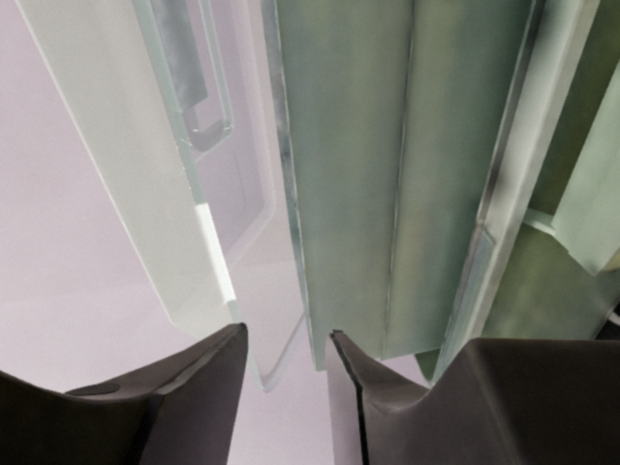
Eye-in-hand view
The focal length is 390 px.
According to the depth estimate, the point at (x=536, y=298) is 21.6 cm from the camera.
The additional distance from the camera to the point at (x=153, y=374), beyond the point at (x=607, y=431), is 5.5 cm.
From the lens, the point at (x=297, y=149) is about 15.8 cm away.
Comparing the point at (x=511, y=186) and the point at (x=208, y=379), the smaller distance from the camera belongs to the point at (x=208, y=379).
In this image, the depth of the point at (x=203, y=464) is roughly 8.9 cm.
